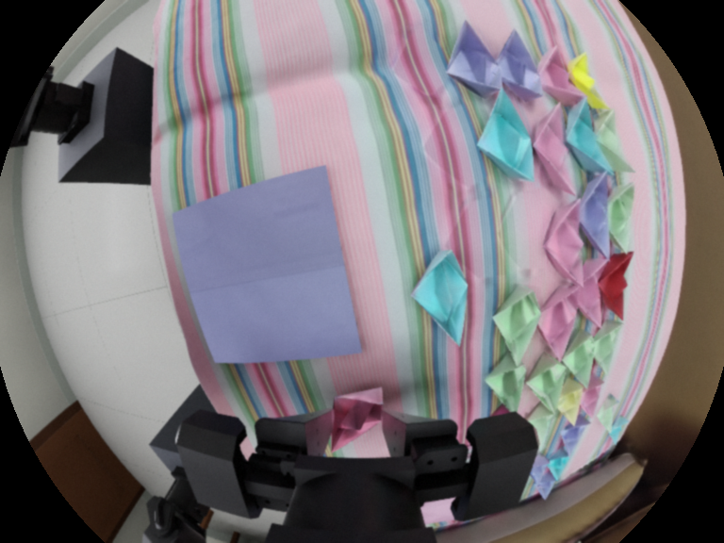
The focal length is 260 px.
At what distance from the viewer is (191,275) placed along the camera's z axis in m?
0.18

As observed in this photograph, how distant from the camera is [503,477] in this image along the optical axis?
82 millimetres

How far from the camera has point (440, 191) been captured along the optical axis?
6.68 inches

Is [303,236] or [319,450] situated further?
[303,236]

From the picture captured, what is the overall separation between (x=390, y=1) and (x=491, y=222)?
0.20 meters

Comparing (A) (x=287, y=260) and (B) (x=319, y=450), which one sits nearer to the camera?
(B) (x=319, y=450)

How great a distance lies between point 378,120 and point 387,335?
16.2 centimetres

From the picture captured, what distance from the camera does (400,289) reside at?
0.19 meters

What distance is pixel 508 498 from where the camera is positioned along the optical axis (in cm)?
8.0

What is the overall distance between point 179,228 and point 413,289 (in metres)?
0.20

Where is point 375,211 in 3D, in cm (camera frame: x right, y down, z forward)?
(0.9, -4.1, 17.3)

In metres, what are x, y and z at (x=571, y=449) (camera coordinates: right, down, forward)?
(0.286, 0.243, 0.207)

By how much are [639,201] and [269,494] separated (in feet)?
1.32

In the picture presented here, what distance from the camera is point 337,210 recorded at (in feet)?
0.57

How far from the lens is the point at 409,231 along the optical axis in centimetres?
17.6

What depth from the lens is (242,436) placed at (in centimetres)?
9.7

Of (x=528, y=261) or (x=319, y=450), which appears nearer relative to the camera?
(x=319, y=450)

